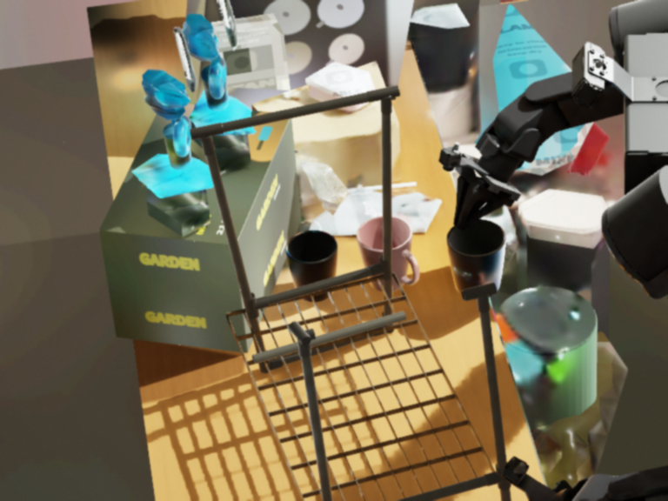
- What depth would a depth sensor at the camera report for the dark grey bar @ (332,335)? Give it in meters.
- Maybe 3.80 metres.
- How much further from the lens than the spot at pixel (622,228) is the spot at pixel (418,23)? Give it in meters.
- It's 1.37 metres deeper.
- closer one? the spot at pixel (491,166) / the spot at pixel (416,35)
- Going with the spot at pixel (491,166).
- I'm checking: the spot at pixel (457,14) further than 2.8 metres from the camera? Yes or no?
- yes
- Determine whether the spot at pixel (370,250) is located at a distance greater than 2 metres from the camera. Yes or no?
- yes
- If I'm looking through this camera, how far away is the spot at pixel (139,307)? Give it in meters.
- The depth is 3.99 metres.
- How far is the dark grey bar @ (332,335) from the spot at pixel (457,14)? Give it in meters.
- The distance is about 0.94 metres.
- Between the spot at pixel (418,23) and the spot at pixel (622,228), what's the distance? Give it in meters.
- Around 1.43 metres, point to point.
